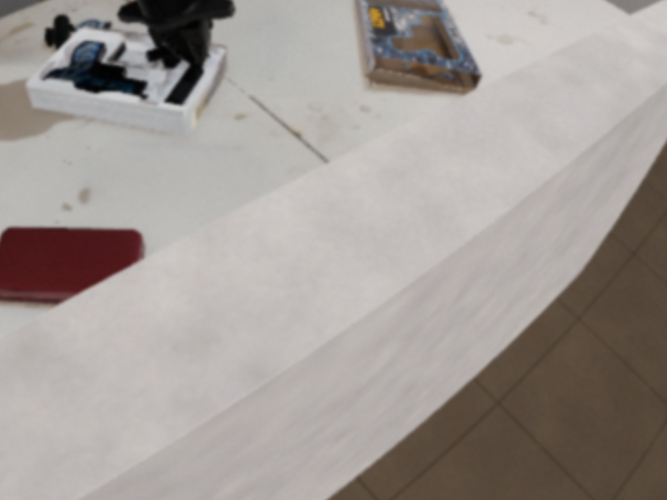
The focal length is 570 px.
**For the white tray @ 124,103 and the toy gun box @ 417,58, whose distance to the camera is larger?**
the toy gun box

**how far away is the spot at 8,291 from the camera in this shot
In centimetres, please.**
approx. 46.8 centimetres

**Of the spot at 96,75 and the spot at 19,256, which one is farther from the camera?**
the spot at 96,75

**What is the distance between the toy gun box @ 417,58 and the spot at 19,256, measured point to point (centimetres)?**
approx. 57.2 centimetres

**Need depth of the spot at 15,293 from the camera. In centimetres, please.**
approx. 47.0 centimetres

